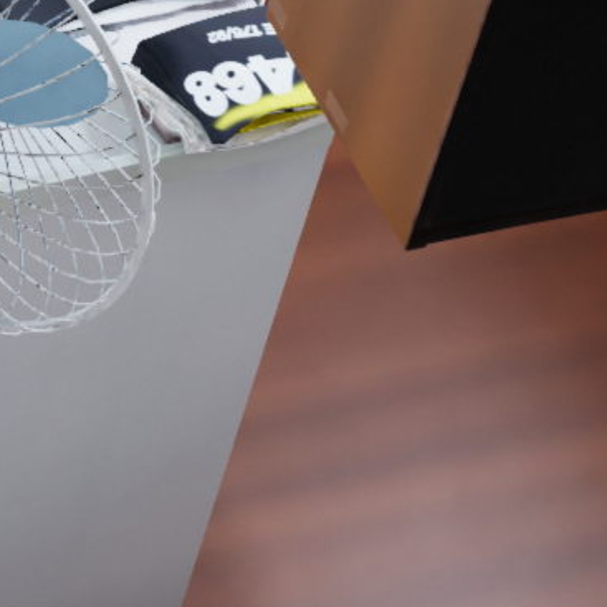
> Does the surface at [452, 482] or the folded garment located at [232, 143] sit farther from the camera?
The surface at [452, 482]
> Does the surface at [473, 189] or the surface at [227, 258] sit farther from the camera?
The surface at [227, 258]
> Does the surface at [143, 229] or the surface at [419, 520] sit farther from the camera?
The surface at [419, 520]
